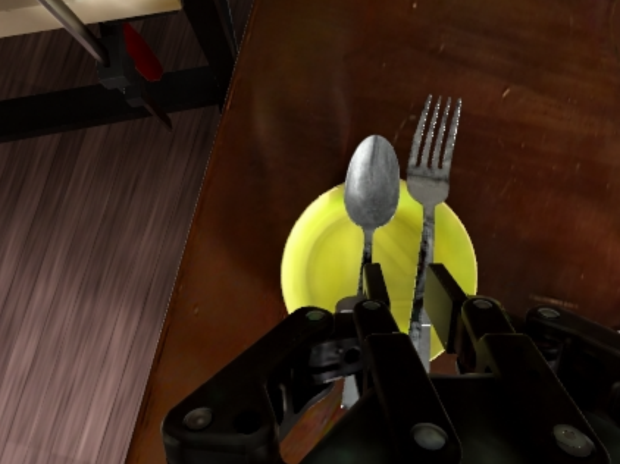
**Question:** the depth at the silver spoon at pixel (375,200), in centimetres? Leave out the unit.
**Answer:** 23.8

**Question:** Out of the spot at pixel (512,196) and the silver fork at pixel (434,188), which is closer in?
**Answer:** silver fork at pixel (434,188)

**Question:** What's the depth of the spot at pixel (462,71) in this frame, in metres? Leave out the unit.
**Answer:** 0.295

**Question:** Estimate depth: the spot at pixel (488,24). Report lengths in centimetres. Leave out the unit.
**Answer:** 29.9

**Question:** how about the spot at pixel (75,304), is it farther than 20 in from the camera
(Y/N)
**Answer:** Y.

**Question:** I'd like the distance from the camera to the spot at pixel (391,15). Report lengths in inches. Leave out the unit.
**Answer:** 11.9

